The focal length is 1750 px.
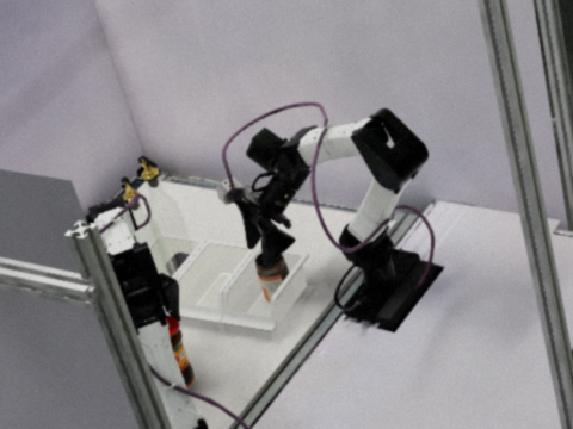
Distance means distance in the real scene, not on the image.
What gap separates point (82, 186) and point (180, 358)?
0.74 m

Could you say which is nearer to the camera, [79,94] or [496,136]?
[496,136]

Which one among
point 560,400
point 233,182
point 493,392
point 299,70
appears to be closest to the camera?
point 560,400

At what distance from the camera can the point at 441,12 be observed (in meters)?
3.35

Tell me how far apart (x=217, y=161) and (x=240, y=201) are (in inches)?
20.66

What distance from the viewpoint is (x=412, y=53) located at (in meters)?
3.44

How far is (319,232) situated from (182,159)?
1.602 feet

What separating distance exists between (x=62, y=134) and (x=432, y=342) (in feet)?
3.36

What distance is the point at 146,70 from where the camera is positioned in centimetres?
387.7

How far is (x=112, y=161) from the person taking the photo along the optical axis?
3968 mm

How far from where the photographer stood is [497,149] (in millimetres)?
3474

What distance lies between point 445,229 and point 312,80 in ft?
1.37

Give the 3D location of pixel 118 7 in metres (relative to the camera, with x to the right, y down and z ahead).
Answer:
(-0.364, -0.450, 3.798)

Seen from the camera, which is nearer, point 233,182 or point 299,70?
point 233,182

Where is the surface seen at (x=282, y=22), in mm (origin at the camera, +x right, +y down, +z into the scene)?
(-9, -395, 3573)

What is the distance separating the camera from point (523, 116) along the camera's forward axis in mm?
2524

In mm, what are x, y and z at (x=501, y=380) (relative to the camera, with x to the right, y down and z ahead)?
(388, 300, 3143)

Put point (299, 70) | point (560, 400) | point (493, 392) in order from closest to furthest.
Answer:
point (560, 400) < point (493, 392) < point (299, 70)

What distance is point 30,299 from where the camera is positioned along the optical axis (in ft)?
7.75

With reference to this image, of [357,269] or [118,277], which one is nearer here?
[118,277]

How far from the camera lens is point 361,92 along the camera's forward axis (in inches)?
140.81

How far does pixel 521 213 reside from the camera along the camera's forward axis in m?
2.62

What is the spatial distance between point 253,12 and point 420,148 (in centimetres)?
61.9
